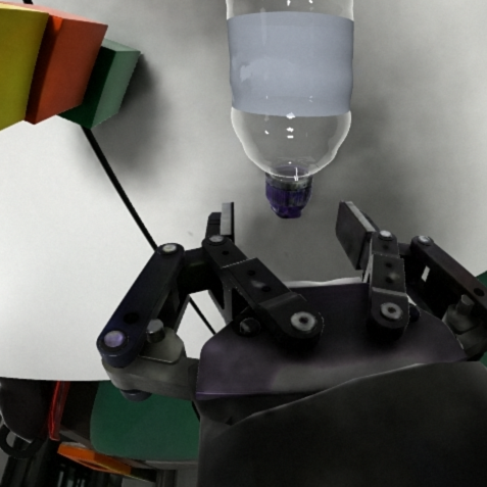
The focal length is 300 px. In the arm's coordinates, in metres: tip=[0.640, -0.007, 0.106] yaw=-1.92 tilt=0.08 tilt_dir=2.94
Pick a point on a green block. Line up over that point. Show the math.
Green block: pixel (109, 82)
Going straight down, the gripper lands at: (280, 198)
Gap right in the picture ≈ -0.102 m
Gap up in the picture ≈ 0.076 m
Picture right, in the arm's axes = (cos(yaw), sin(yaw)) = (cos(-1.92), sin(-1.92)) = (-0.342, -0.940)
Picture up, in the arm's axes = (-sin(yaw), cos(yaw)) = (0.940, -0.342)
Move = gap right × picture right + gap up × picture up = -0.102 × (-0.342, -0.940) + 0.076 × (0.940, -0.342) = (0.106, 0.070) m
Target = tip + move = (0.640, -0.007) + (0.106, 0.070) = (0.746, 0.063) m
Distance to move = √(0.106² + 0.070²) = 0.127 m
Lined up to begin with (within 0.02 m)? 0.127 ≥ 0.02, so no
